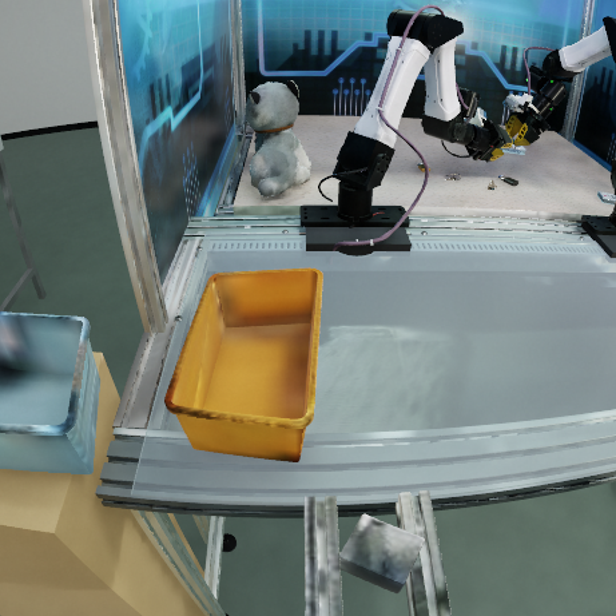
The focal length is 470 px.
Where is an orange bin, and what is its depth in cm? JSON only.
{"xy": [243, 329], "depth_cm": 61.8}
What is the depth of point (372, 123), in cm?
75.5
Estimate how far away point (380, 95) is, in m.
0.745
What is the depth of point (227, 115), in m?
1.326
